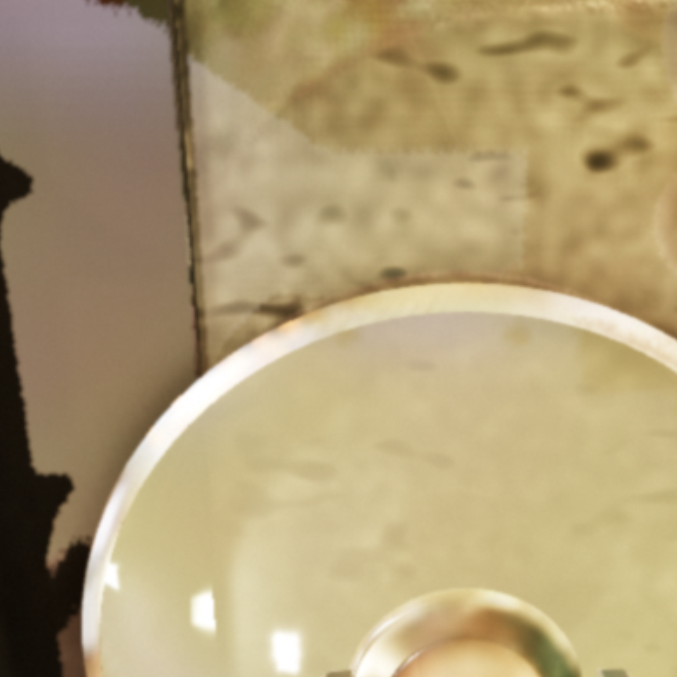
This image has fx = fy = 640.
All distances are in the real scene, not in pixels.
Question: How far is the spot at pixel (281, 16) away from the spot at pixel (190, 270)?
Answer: around 2.5 inches

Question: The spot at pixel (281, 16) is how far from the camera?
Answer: around 6.0 inches

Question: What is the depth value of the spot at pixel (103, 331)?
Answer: around 6.6 inches

